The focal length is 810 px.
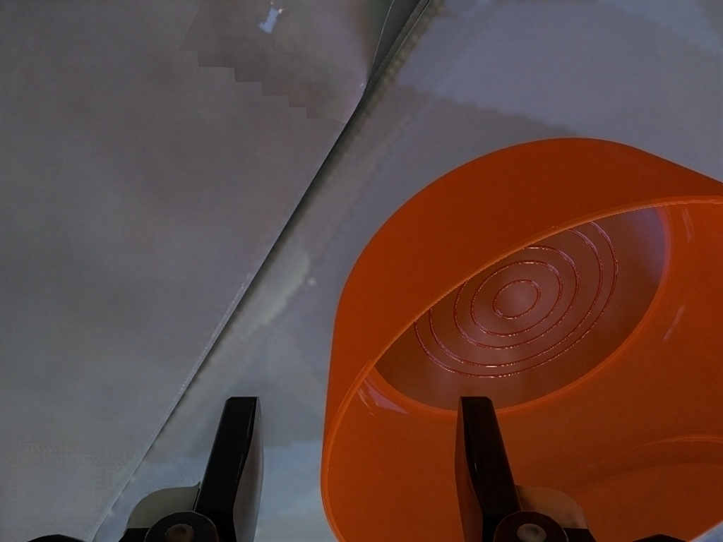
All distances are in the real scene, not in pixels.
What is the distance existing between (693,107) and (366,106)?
0.252 ft

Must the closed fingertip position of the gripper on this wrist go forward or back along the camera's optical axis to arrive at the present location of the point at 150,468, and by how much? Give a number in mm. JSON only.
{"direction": "forward", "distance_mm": 39}

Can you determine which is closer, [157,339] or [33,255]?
[33,255]

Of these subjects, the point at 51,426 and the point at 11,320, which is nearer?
the point at 11,320

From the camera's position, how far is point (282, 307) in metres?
0.196

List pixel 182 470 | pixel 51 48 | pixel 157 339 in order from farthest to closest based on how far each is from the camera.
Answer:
pixel 182 470
pixel 157 339
pixel 51 48

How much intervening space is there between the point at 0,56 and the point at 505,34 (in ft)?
0.318

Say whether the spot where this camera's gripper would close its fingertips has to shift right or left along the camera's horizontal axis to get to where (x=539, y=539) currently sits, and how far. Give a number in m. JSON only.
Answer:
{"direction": "right", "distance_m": 0.029}

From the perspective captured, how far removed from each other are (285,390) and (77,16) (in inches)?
4.20

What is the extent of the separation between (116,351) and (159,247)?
31 millimetres

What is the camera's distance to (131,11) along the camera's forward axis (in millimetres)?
146

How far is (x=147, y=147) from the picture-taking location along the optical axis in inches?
6.41

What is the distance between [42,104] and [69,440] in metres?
0.092

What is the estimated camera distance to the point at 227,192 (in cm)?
17.4

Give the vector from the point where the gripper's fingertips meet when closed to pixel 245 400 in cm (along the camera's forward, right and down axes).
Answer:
(-1.0, -2.3, -0.7)

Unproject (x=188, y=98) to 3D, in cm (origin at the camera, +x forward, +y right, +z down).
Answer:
(15.9, -3.4, -3.4)

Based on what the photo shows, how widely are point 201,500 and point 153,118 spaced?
73 millimetres

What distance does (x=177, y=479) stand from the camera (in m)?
0.223

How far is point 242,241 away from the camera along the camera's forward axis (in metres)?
0.183

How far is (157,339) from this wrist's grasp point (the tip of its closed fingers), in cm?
5.3

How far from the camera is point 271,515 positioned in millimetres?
242

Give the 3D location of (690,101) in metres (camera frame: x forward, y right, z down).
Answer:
(0.186, 0.075, -0.039)

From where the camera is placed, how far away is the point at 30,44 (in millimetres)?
145

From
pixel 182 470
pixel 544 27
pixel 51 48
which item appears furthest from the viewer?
pixel 182 470

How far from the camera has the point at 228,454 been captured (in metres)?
0.154

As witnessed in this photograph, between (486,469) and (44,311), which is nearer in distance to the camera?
(486,469)

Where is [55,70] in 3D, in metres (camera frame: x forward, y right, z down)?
(0.149, -0.056, -0.037)
